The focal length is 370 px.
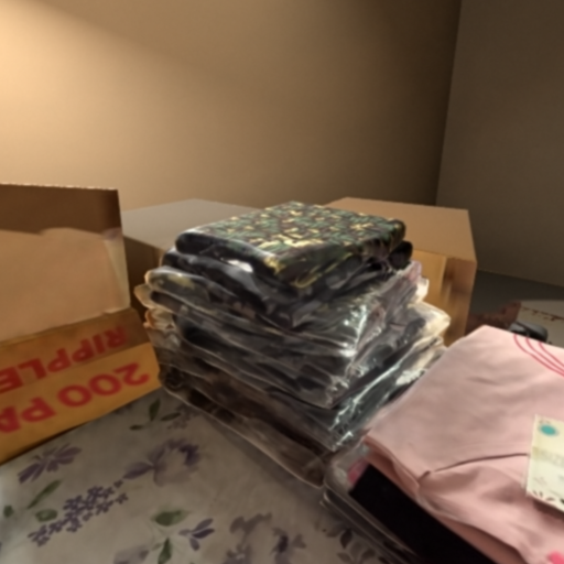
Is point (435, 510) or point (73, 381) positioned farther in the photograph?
point (73, 381)

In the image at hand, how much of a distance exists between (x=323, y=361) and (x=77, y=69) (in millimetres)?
1116

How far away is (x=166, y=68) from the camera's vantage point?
1.19 m

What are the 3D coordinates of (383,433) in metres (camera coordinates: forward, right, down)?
(0.322, 0.089, 0.133)

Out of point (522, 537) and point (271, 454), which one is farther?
point (271, 454)

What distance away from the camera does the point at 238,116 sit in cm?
143.2

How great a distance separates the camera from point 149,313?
1.673 feet

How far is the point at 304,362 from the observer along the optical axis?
33.9 centimetres

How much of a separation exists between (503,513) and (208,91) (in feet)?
4.62

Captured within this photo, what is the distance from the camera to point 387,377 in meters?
0.41

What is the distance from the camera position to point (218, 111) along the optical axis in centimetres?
136.5

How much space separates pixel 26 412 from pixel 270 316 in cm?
33.0

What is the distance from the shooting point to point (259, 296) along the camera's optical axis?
0.35 meters

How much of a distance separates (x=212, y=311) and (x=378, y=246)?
0.20 meters

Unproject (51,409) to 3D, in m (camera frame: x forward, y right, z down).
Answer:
(0.455, -0.290, 0.160)

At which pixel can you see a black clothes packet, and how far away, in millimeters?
[272,294], 355 millimeters

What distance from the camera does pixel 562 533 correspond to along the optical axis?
0.25m

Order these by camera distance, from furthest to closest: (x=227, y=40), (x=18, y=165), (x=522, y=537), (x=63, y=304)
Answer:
(x=227, y=40) → (x=18, y=165) → (x=63, y=304) → (x=522, y=537)
